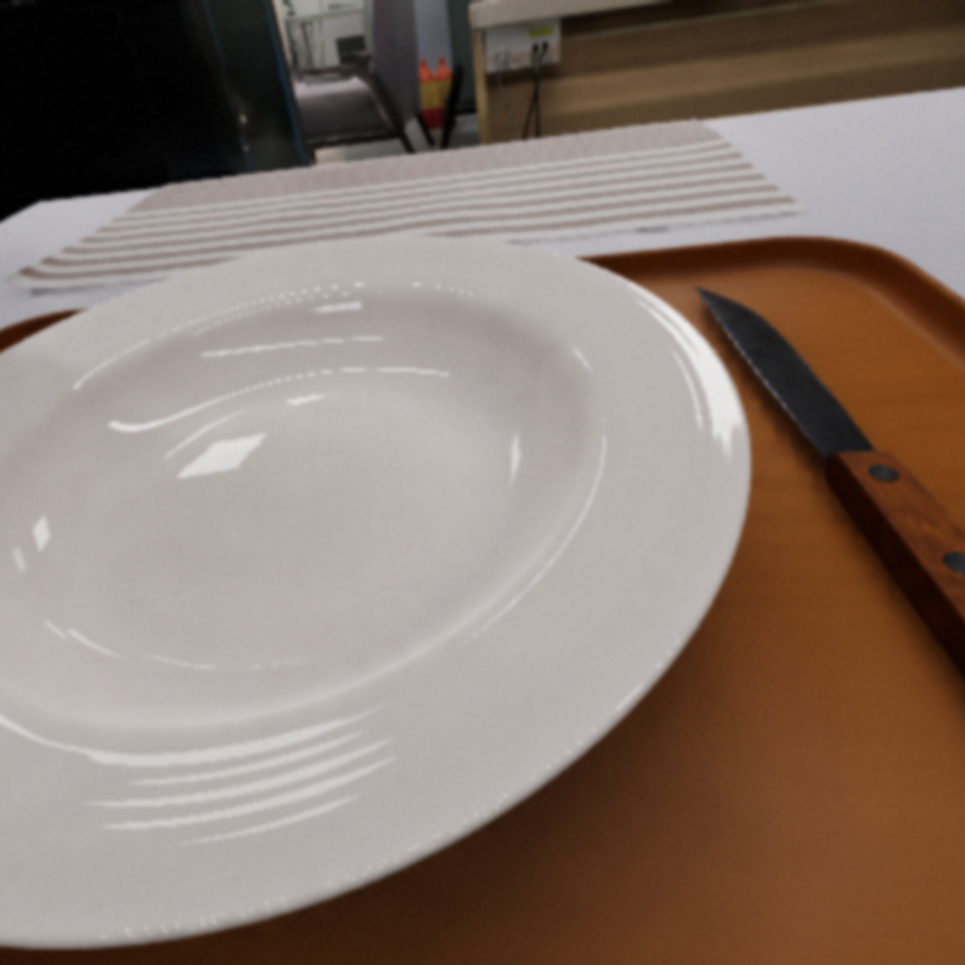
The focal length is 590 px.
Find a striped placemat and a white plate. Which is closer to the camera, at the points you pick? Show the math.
Striped placemat: pixel (465, 193), depth ≈ 39.0 cm
White plate: pixel (224, 521), depth ≈ 15.4 cm
Compare the depths: 15.4 < 39.0
Closer to the camera: white plate
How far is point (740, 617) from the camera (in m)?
0.123
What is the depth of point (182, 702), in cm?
11.0
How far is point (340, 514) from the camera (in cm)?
15.0
